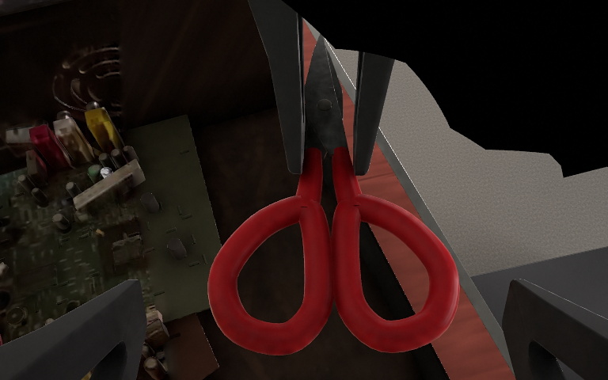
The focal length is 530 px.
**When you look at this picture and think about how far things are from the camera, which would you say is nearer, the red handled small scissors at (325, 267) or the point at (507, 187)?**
That would be the red handled small scissors at (325, 267).

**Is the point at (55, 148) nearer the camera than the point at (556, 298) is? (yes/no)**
No.

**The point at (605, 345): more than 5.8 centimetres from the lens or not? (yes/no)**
Yes.

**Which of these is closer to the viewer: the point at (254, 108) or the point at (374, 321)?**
It looks like the point at (374, 321) is nearer.

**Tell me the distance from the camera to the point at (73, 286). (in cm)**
30.1 centimetres, roughly.

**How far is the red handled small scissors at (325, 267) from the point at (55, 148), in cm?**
Straight line: 24.8 centimetres.

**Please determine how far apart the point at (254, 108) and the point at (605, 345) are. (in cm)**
About 32.6 centimetres apart.

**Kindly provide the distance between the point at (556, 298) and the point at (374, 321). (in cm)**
Roughly 4.2 centimetres in a straight line.

